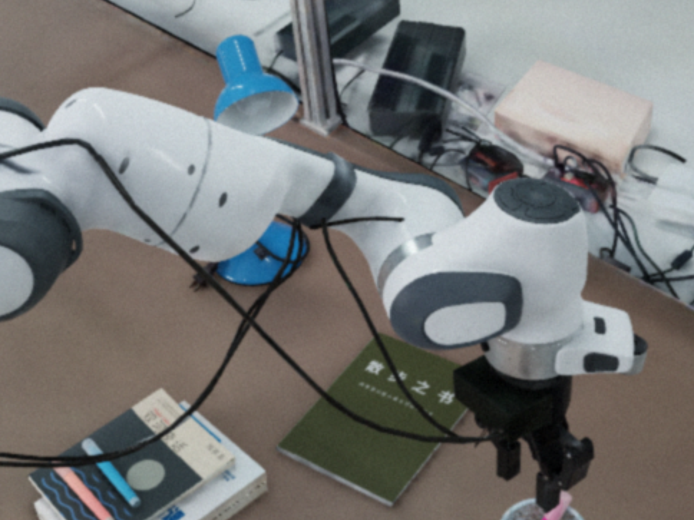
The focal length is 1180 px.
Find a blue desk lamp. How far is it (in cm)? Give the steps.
Position in the image: (257, 98)
Edges: (218, 62), (273, 130)
Size in pixels = √((273 − 218)² + (130 − 62)²) = 87 px
Actual size ≈ 11.8 cm
Distance = focal length × actual size ÷ size in pixels = 1180 × 11.8 ÷ 87 = 160.0 cm
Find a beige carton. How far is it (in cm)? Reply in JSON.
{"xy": [580, 112], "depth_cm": 186.6}
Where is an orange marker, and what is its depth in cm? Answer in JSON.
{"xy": [98, 506], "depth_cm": 141.9}
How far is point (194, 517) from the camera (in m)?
1.414
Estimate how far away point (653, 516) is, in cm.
134.5
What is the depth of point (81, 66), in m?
2.338
